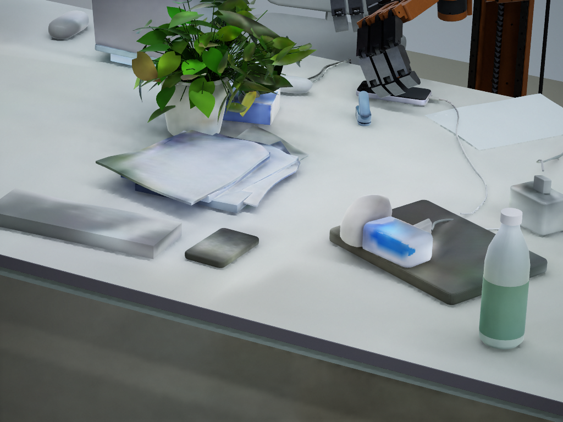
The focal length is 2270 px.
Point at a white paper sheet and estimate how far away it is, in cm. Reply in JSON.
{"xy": [497, 131], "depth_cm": 472.0}
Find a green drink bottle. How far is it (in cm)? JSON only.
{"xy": [509, 317], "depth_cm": 379.5}
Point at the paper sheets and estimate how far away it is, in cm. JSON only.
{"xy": [205, 160], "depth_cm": 443.1}
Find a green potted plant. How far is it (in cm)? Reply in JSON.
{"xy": [203, 98], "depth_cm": 448.6}
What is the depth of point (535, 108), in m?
4.844
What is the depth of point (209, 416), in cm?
510.2
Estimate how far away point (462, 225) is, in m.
4.223
